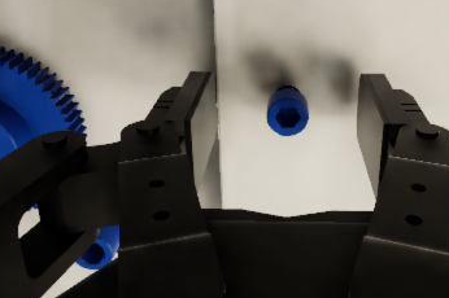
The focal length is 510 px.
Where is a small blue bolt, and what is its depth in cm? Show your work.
Location: (287, 121)
Endpoints: (287, 85), (287, 135)
Span in the image = 135 - 85 = 50 px
Actual span ≈ 1.5 cm
Depth = focal length · actual span / span in the image = 510 · 1.5 / 50 = 15.3 cm
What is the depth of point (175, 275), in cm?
6.1
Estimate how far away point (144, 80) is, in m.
0.178
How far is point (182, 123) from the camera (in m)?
0.120
